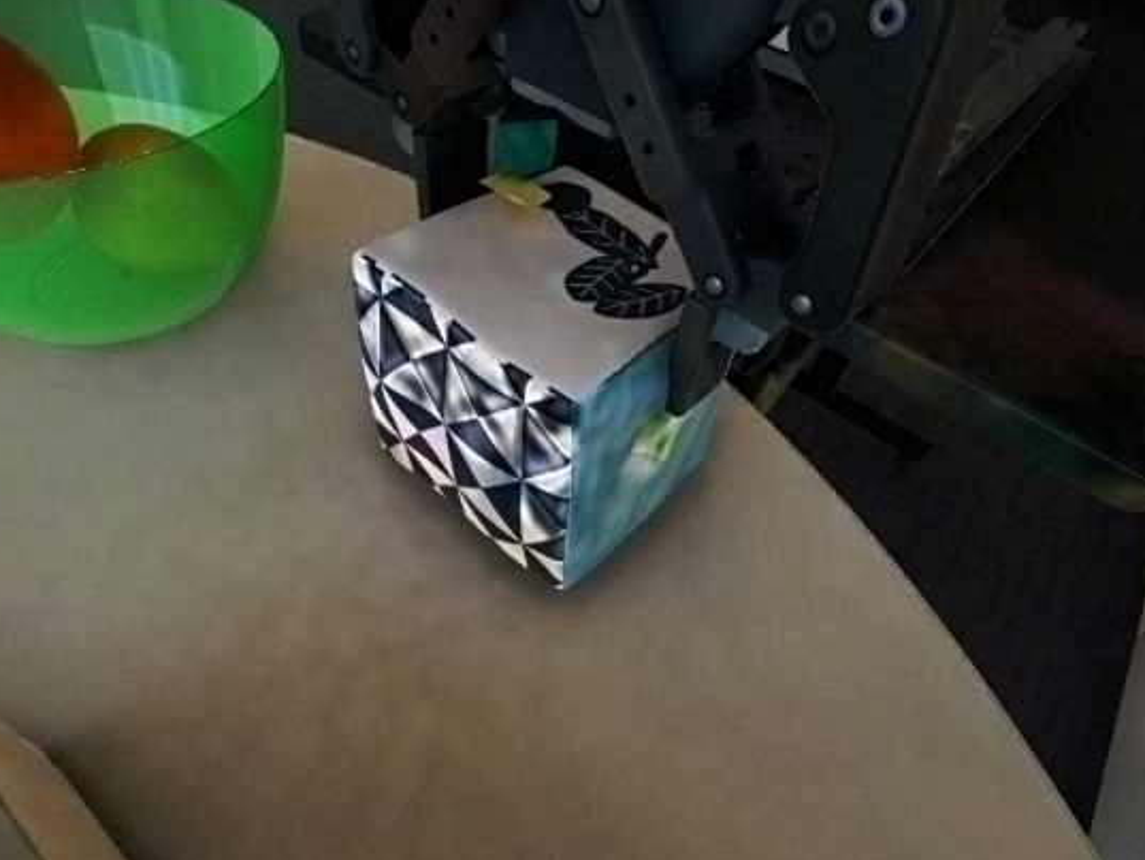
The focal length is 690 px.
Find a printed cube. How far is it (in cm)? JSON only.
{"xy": [566, 385], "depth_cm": 14.9}
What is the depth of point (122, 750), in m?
0.169
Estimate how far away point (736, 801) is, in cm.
17.6
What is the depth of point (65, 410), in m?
0.234
